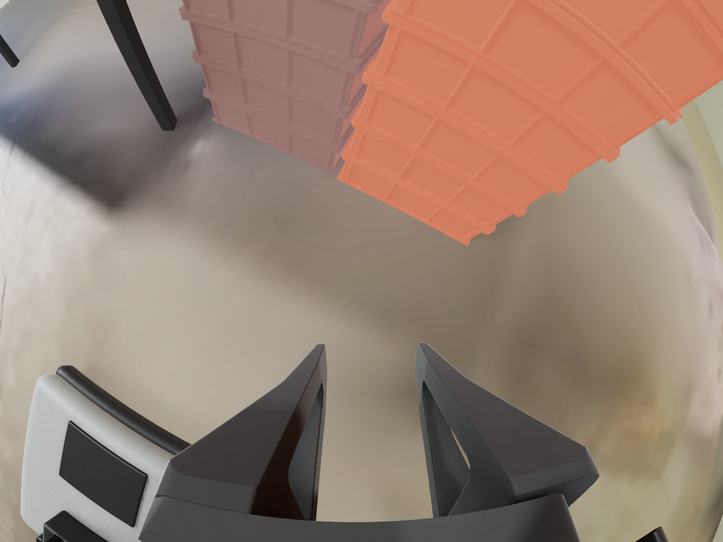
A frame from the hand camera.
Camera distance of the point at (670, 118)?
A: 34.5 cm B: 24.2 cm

B

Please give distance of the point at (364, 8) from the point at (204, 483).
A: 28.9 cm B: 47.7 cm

B

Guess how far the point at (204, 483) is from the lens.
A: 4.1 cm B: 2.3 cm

A

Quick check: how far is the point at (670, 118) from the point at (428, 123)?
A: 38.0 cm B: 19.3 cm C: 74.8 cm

A

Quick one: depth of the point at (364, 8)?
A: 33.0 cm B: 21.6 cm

A

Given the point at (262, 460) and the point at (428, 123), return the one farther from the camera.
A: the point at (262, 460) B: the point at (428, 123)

B

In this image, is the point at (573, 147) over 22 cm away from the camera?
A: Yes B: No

A

